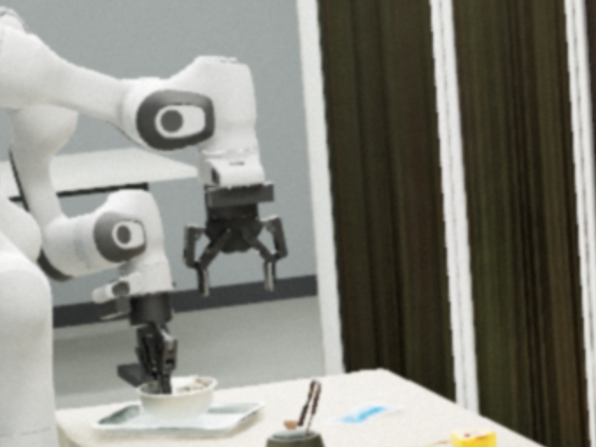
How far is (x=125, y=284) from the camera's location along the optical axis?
4.498 metres

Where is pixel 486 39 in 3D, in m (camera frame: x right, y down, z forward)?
(0.326, -0.318, 4.683)

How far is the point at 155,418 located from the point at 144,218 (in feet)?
1.096

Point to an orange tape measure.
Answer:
(465, 444)

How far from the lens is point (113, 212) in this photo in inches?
175.80

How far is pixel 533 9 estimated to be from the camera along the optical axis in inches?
175.80

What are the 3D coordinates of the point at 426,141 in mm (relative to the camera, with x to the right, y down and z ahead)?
(235, -150, 4939)

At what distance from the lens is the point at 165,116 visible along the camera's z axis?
12.393ft

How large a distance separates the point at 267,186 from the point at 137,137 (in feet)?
0.643

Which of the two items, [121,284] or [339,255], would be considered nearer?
[121,284]

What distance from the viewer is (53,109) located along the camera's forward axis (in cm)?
439.1

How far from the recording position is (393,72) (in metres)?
5.021

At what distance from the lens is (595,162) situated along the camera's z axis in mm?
4307

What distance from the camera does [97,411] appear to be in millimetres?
4662

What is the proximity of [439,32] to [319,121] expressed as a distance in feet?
1.654

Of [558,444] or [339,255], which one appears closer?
[558,444]

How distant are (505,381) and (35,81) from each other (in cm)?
135.7

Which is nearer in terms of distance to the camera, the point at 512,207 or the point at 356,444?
the point at 356,444
